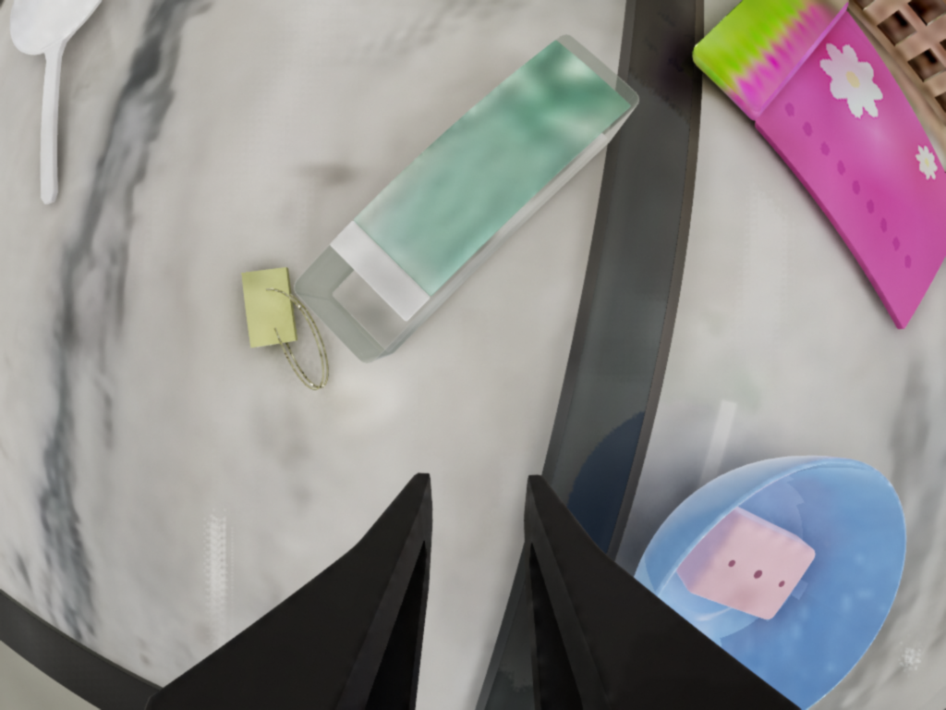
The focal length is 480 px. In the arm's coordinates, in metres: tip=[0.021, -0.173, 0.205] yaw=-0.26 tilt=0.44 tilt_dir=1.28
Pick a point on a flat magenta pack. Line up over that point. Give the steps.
Flat magenta pack: pixel (795, 63)
Spot straight below the gripper: (476, 408)
Gap right in the picture ≈ 0.175 m
Gap up in the picture ≈ 0.186 m
Picture right, in the arm's axes = (cos(yaw), sin(yaw)) = (cos(-0.26), sin(-0.26)) = (0.966, -0.257)
Picture up, in the arm's axes = (-sin(yaw), cos(yaw)) = (0.257, 0.966)
Move = gap right × picture right + gap up × picture up = 0.175 × (0.966, -0.257) + 0.186 × (0.257, 0.966) = (0.217, 0.135) m
Target = tip + move = (0.021, -0.173) + (0.217, 0.135) = (0.238, -0.038) m
Distance to move = √(0.217² + 0.135²) = 0.256 m
Already lined up (within 0.02 m)? 0.256 ≥ 0.02, so no
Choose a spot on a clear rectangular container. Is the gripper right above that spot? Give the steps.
Clear rectangular container: pixel (450, 201)
Spot straight below the gripper: (476, 408)
Gap right in the picture ≈ -0.010 m
Gap up in the picture ≈ 0.080 m
Picture right, in the arm's axes = (cos(yaw), sin(yaw)) = (cos(-0.26), sin(-0.26)) = (0.966, -0.257)
Picture up, in the arm's axes = (-sin(yaw), cos(yaw)) = (0.257, 0.966)
Move = gap right × picture right + gap up × picture up = -0.010 × (0.966, -0.257) + 0.080 × (0.257, 0.966) = (0.011, 0.080) m
Target = tip + move = (0.021, -0.173) + (0.011, 0.080) = (0.032, -0.093) m
Distance to move = √(0.011² + 0.080²) = 0.081 m
Lined up (within 0.02 m)? 0.081 ≥ 0.02, so no
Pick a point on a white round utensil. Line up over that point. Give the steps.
White round utensil: pixel (50, 37)
Spot straight below the gripper: (476, 408)
Gap right in the picture ≈ -0.298 m
Gap up in the picture ≈ 0.245 m
Picture right, in the arm's axes = (cos(yaw), sin(yaw)) = (cos(-0.26), sin(-0.26)) = (0.966, -0.257)
Picture up, in the arm's axes = (-sin(yaw), cos(yaw)) = (0.257, 0.966)
Move = gap right × picture right + gap up × picture up = -0.298 × (0.966, -0.257) + 0.245 × (0.257, 0.966) = (-0.225, 0.313) m
Target = tip + move = (0.021, -0.173) + (-0.225, 0.313) = (-0.204, 0.140) m
Distance to move = √((-0.225)² + 0.313²) = 0.385 m
Already lined up (within 0.02 m)? 0.385 ≥ 0.02, so no
